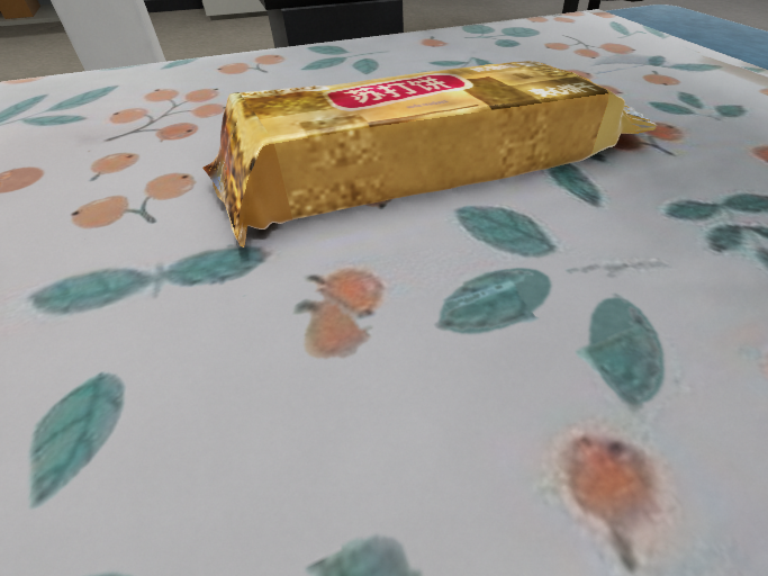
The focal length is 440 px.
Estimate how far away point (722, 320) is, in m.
0.15
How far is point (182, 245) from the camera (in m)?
0.18
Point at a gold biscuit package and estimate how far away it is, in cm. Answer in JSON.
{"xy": [359, 150], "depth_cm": 18.2}
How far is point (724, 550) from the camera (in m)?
0.10
